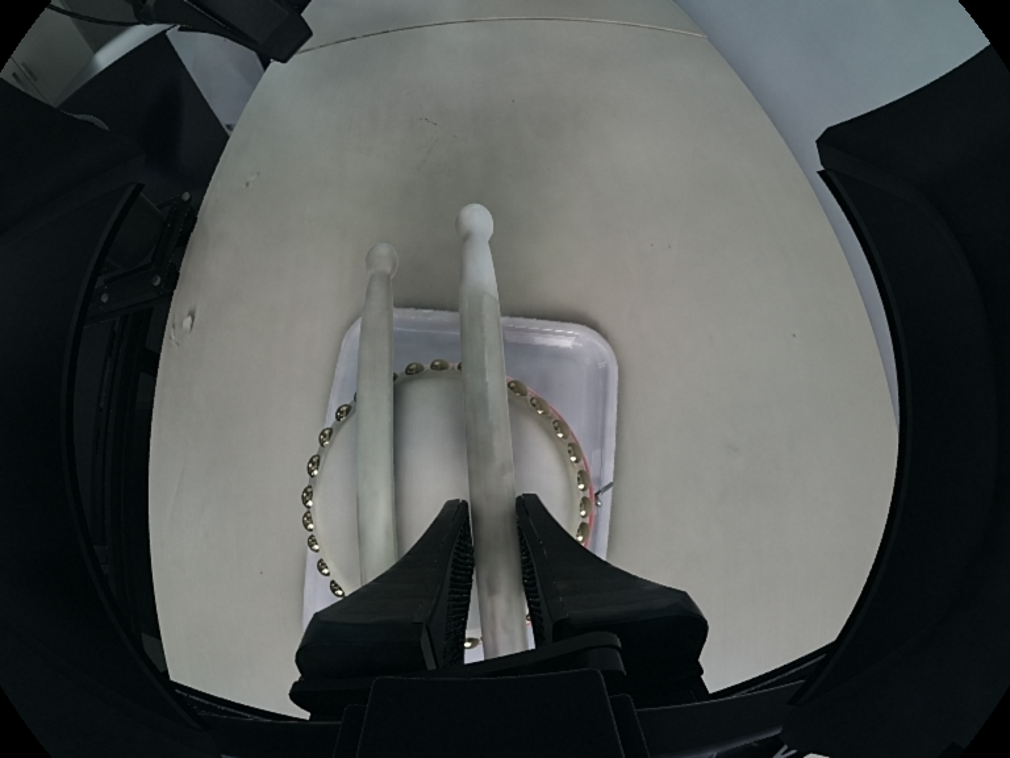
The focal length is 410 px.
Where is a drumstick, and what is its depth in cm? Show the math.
Pixel: (483, 461)
Opposite edges: (465, 432), (510, 429)
Apparent size = sqrt((510 - 465)^2 + (432 - 429)^2) = 45 px
True size ≈ 1.4 cm
Distance = focal length * true size / apparent size = 410 * 1.4 / 45 = 12.8 cm
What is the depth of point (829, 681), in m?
0.009
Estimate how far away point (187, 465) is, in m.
0.261
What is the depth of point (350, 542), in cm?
14.3
